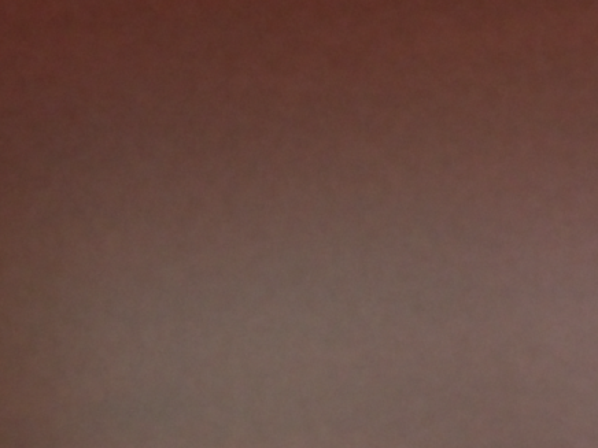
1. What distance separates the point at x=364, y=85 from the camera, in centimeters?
Roughly 17.8 cm
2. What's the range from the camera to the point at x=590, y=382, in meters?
Roughly 0.168 m
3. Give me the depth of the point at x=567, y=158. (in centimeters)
Roughly 17.6 cm
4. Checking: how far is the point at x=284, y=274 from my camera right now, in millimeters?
Roughly 171 mm
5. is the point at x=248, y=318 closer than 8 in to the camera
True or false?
True
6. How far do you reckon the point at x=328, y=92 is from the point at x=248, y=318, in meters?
Roughly 0.030 m
